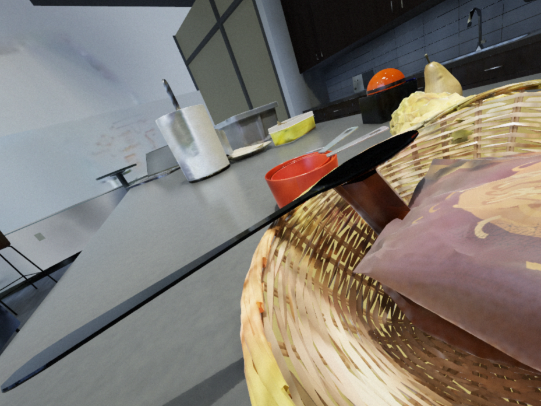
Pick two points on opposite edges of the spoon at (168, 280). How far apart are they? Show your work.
True size ≈ 21.7 cm
Edges: (5, 380), (417, 130)
Apparent size = √((417 − 5)² + (380 − 130)²) = 482 px
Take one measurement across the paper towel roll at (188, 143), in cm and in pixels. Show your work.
True size ≈ 17.8 cm
Edges: (172, 153), (217, 128)
Apparent size = √((217 − 172)² + (153 − 128)²) = 51 px
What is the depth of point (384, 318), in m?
0.106
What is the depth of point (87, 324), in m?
0.091
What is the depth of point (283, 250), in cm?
9.7
